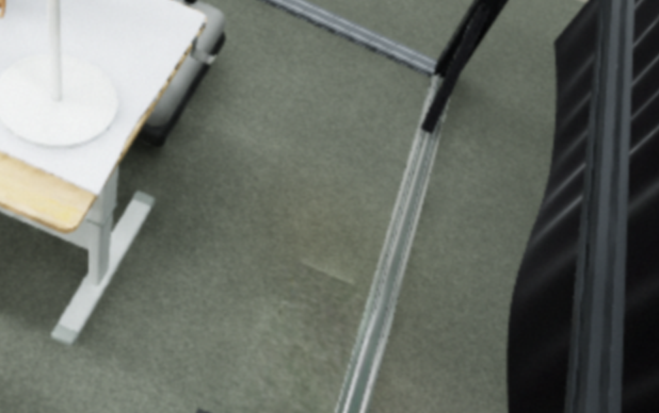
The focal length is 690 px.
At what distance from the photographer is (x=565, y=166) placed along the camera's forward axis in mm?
2260

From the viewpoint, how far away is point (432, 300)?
197.1 centimetres

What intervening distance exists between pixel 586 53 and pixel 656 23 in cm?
45.3

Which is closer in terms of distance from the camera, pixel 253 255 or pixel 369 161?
pixel 253 255

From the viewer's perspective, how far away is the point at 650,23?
2153 mm

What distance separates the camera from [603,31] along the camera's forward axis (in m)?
1.128

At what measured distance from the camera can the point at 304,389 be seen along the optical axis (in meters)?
1.711

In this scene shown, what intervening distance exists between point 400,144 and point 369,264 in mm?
480

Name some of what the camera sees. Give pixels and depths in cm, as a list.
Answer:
- white utensil stand (36, 97): 120.3 cm

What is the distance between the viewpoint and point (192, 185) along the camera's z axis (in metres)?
1.934

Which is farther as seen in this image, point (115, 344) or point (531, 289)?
point (531, 289)

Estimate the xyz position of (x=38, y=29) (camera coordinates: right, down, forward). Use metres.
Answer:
(-0.555, -0.337, 1.299)

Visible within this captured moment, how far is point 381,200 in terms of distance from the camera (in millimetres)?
2111

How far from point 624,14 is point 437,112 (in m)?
1.132

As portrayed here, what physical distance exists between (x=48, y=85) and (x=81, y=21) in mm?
188

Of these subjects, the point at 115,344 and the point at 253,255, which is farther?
the point at 253,255

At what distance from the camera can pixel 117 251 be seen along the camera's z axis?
172.6cm

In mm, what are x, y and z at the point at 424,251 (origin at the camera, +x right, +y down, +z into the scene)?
(278, 135, 2057)
